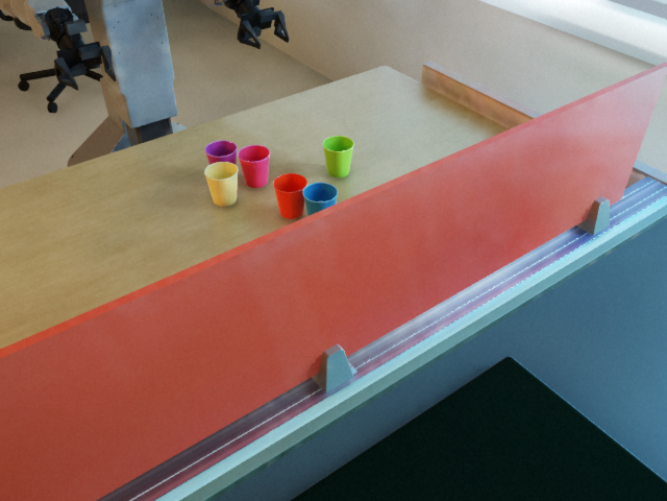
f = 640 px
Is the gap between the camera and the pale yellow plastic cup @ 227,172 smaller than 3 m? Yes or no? yes
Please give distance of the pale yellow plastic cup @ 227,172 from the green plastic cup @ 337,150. Just about 0.28 m.
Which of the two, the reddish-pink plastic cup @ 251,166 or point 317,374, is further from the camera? Farther: the reddish-pink plastic cup @ 251,166
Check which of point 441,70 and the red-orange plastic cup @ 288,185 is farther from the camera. Point 441,70 is farther.
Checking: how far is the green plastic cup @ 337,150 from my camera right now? It's about 1.60 m away.
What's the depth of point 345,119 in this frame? Depth: 1.81 m.
